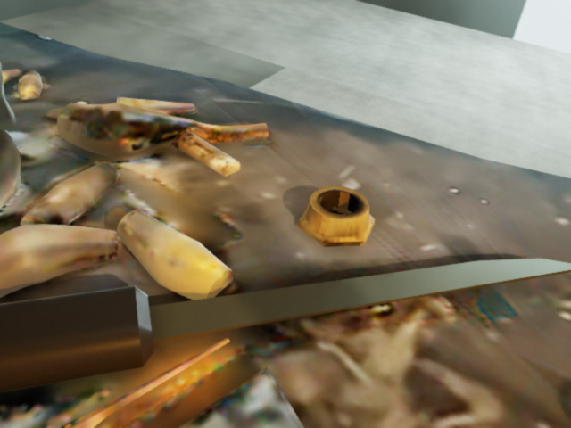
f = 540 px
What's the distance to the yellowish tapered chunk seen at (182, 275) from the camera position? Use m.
0.158 m.
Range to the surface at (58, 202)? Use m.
It's 0.182 m away.
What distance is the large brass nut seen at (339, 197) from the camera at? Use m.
It's roughly 0.199 m from the lens.
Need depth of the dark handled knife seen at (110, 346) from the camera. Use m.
It's roughly 0.129 m from the lens.
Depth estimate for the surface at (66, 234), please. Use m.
0.165 m, roughly.
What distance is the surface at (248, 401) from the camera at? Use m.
I'd say 0.123 m.
